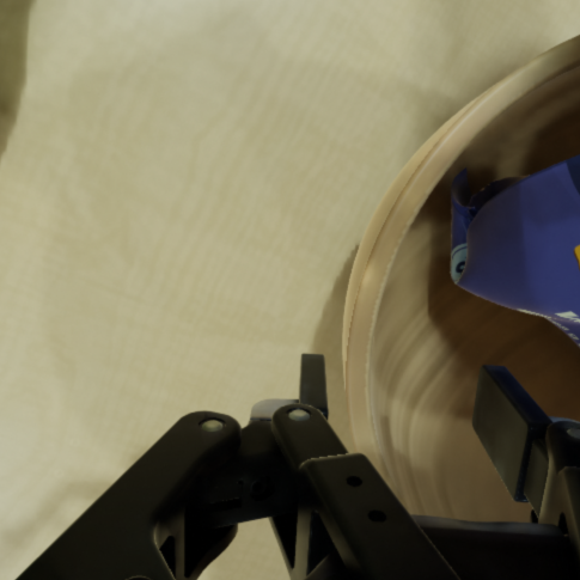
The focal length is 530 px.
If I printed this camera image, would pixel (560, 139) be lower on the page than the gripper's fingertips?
no

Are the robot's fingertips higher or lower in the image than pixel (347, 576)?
higher

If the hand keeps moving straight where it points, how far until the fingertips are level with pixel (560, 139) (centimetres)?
approx. 16.2 centimetres

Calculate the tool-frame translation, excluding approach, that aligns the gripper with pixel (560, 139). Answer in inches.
right 4.5 inches; up 3.0 inches

